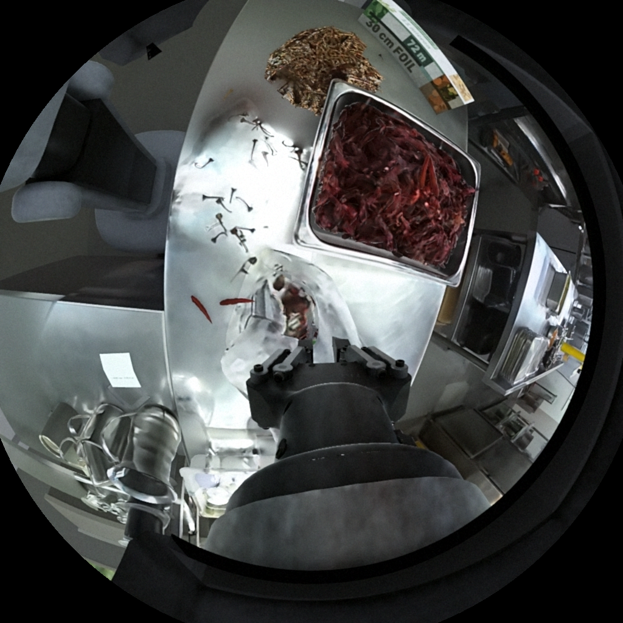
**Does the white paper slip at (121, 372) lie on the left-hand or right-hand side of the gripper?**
left

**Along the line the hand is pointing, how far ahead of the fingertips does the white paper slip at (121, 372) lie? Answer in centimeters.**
10.3 cm

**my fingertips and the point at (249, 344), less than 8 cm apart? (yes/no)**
no

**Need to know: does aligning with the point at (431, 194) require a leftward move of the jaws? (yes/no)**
no

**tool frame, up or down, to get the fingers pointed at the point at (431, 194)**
up

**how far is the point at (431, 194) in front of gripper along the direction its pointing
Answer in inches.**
3.2 in

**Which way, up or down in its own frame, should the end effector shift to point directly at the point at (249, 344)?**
down

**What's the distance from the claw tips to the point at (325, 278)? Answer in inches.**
4.7 in

